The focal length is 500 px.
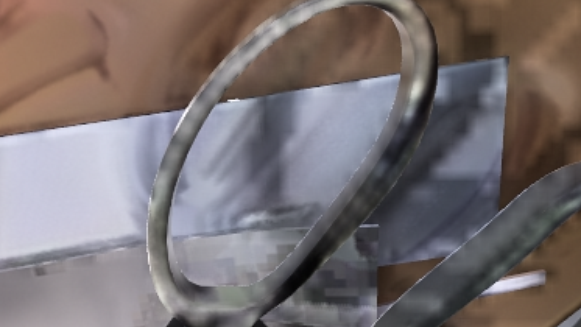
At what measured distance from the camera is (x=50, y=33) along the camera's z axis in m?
0.13

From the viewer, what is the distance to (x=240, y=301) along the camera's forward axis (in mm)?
130

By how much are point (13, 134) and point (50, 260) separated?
0.158 ft

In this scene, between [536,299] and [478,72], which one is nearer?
[478,72]

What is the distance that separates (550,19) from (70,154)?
0.483 ft

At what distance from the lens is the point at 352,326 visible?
0.19 metres

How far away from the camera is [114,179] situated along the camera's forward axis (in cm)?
15.3

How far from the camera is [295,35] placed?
143 millimetres

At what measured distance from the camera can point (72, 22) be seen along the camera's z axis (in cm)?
12.8

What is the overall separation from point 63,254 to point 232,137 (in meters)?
0.07

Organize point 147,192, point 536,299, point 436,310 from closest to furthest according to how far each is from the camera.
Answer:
point 436,310 < point 147,192 < point 536,299

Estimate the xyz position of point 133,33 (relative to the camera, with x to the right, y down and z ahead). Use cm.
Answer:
(-4.5, -3.7, 13.4)

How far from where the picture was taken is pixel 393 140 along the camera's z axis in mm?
116

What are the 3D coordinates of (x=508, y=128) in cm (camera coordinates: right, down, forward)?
(6.6, -1.2, 17.2)

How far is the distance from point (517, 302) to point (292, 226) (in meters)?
0.10

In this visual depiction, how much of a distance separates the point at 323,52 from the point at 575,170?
6.6 cm

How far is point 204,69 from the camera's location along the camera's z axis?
0.14m

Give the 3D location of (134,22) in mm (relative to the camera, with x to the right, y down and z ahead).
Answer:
(-44, -40, 132)

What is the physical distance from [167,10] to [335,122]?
0.06 meters

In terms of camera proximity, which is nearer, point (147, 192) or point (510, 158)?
point (147, 192)

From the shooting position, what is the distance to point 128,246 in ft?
0.54

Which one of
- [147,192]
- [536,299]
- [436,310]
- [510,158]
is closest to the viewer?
[436,310]

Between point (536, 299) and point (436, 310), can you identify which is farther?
point (536, 299)
